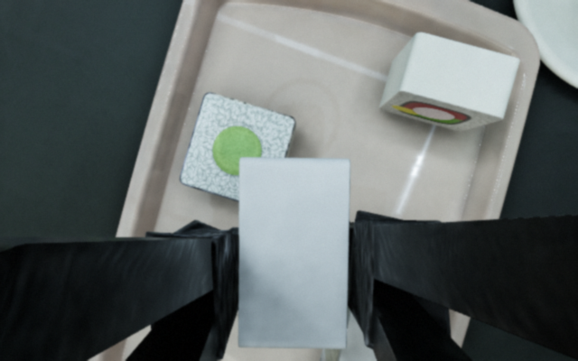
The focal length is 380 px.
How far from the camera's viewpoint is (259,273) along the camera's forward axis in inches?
2.94

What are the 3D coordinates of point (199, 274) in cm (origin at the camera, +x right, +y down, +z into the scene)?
(-1.4, 1.5, 6.0)

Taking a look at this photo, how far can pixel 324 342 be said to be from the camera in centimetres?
7.4

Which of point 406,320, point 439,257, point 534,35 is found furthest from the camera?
point 534,35

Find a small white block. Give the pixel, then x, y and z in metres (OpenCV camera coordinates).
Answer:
(302, 270), at (0.003, 0.017, 0.075)

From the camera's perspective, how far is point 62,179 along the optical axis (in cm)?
17.4

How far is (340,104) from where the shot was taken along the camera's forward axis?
0.169m

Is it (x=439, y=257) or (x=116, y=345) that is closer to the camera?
(x=439, y=257)

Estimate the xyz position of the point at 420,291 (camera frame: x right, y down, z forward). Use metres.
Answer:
(0.017, 0.014, 0.050)

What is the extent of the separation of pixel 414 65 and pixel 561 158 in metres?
0.091

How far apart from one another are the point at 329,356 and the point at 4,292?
157mm

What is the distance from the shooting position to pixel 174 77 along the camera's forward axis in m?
0.160

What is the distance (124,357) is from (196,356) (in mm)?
133

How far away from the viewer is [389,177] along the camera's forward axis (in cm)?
16.9

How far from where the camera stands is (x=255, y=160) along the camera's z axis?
2.95 inches

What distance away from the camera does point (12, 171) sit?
0.572 ft

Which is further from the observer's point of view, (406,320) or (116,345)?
(116,345)

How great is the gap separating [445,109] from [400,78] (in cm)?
2.0
